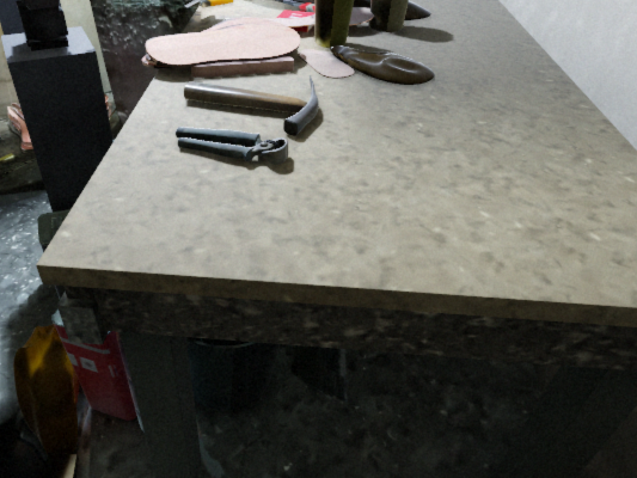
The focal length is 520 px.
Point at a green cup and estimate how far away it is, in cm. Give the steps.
Position in the image: (334, 12)
Edge pixels: (315, 3), (353, 4)
Apparent size = sqrt((353 - 315)^2 + (4 - 3)^2) = 38 px
Physical size ≈ 6.4 cm
Depth = focal length * physical size / apparent size = 520 * 6.4 / 38 = 87.6 cm
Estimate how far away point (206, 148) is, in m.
0.621
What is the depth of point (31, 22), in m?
0.857
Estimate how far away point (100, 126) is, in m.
0.964
